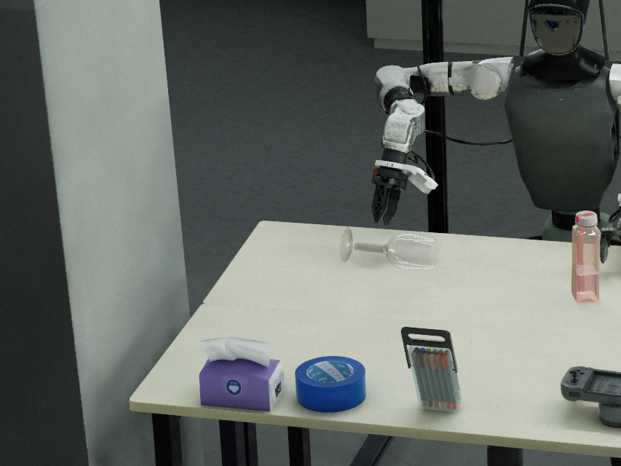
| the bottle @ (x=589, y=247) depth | 4.24 metres |
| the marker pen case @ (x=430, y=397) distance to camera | 3.90 metres |
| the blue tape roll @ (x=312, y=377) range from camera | 4.00 metres |
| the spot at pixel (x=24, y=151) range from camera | 3.86 metres |
